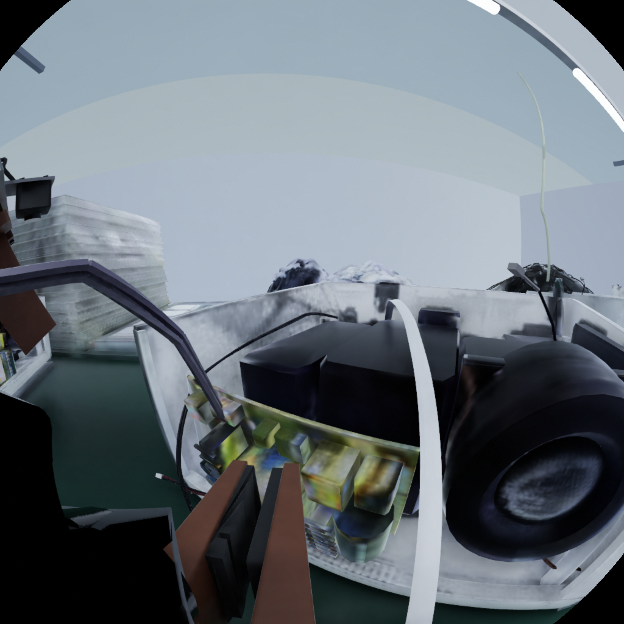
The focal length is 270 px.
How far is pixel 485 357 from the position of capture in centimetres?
8.6

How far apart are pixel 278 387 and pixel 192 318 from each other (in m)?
0.06

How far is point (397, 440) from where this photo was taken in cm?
10.5

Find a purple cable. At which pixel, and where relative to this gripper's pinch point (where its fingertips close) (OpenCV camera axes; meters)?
(99, 280), offset (-0.040, -0.062, -0.012)

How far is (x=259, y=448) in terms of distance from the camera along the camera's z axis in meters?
0.10

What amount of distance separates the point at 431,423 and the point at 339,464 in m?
0.03

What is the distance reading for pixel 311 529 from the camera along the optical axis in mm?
76

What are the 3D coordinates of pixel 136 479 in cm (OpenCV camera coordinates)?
(-12.3, 11.8, 13.8)

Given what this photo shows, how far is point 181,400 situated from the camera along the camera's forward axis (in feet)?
0.43

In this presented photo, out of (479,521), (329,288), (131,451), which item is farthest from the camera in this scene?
(329,288)

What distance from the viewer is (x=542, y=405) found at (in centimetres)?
4.8

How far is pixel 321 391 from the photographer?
0.12 meters

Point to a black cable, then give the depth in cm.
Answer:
[181,427], 11.5 cm

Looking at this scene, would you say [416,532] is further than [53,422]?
No

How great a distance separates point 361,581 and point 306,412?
0.298 feet

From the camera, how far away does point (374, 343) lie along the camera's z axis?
0.15 m

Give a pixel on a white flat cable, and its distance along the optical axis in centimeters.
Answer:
[428,432], 7.2 centimeters

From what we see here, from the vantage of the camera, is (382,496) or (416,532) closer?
(382,496)

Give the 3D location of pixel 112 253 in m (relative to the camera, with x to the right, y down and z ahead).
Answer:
(-0.433, -0.126, 0.470)

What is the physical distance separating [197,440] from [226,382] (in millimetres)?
42
